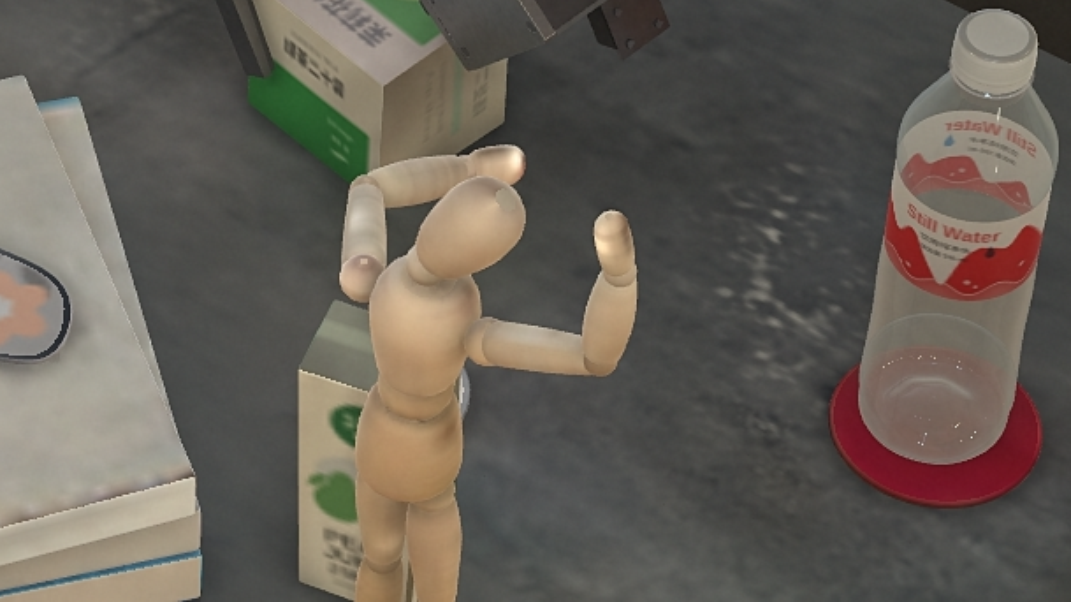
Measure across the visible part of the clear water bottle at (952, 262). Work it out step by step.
Physical size ≈ 6.1 cm
Endpoints: (881, 250), (1035, 276)
Apparent size = √((1035 − 881)² + (276 − 250)²) = 156 px
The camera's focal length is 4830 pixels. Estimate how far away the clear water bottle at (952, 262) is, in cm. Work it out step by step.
Distance = focal length × physical size / apparent size = 4830 × 6.1 / 156 = 188.9 cm
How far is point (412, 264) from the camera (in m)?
1.658
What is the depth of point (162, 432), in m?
1.875
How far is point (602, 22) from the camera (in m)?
2.011
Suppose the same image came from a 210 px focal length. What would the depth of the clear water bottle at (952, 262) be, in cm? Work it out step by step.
Distance = focal length × physical size / apparent size = 210 × 6.1 / 156 = 8.2 cm
